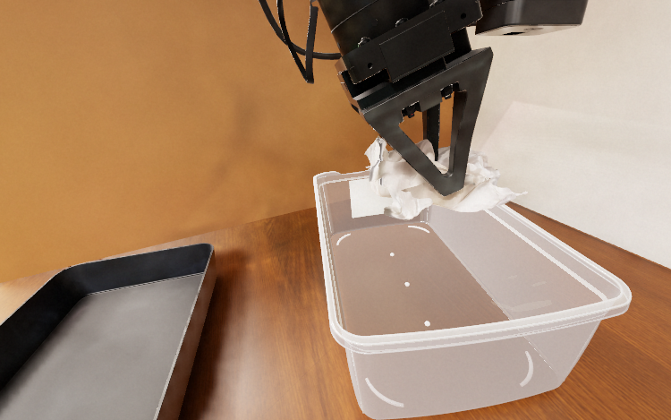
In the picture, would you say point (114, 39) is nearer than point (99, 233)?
Yes

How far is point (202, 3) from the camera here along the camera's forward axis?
1.360 feet

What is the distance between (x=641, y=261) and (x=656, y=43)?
24.0 centimetres

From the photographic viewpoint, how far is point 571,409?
0.706 feet

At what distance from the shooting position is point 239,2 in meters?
0.429

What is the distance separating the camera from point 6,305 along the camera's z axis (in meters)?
0.391

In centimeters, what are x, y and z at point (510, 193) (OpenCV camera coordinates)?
(11.5, -1.1, 19.7)

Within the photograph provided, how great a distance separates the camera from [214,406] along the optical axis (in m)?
0.244

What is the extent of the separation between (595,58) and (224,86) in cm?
49.6

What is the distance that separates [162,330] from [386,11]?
35.2cm

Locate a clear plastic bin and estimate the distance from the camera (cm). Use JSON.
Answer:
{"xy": [475, 334], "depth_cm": 16.2}

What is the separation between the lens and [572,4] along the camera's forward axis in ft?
0.484

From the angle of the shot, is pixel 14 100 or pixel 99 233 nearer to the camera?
pixel 14 100

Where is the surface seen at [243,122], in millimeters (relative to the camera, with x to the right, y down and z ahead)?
(-148, -142, 487)

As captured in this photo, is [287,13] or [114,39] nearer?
[114,39]

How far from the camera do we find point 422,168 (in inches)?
7.07

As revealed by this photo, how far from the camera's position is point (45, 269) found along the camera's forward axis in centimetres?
45.6

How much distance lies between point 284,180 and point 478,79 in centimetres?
42.8
